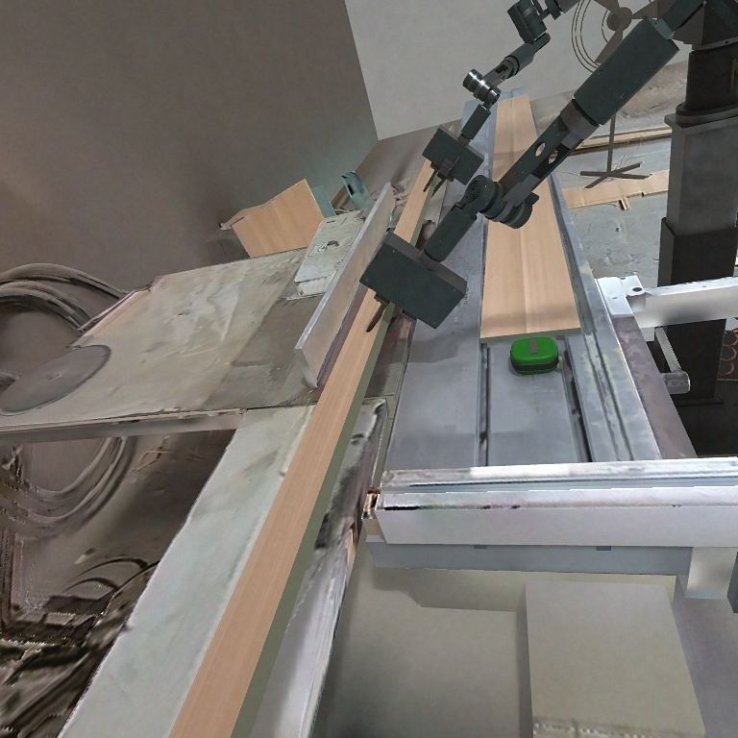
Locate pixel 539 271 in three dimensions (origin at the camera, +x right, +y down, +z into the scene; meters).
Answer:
(0.359, -0.205, 1.029)

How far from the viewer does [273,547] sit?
0.564 meters

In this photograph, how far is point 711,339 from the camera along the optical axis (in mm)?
1334

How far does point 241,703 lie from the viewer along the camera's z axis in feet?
1.266

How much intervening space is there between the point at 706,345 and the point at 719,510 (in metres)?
1.087

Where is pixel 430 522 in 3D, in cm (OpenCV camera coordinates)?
(7.1, 17.5, 55.8)

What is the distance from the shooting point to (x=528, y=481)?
1.776 ft

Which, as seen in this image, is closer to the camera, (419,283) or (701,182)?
(419,283)

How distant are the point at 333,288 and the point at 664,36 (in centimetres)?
68.6

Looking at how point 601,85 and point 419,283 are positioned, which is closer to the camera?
point 601,85

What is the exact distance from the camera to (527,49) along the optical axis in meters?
1.338

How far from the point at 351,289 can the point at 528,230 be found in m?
0.470

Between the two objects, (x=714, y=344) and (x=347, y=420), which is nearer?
(x=347, y=420)

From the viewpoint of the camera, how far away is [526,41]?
54.84 inches

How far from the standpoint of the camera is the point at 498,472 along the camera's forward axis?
56.4 centimetres

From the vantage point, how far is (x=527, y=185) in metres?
0.659

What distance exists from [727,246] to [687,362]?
34.8 centimetres

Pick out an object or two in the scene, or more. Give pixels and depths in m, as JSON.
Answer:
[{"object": "light wooden plank", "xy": [235, 684], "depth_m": 0.417}, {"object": "grey rip fence", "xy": [356, 239], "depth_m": 1.261}, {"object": "saw blade", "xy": [22, 399], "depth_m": 1.226}, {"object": "silver crosscut fence bar", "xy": [576, 498], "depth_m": 0.509}, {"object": "green rounded case", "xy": [535, 360], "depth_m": 0.762}]
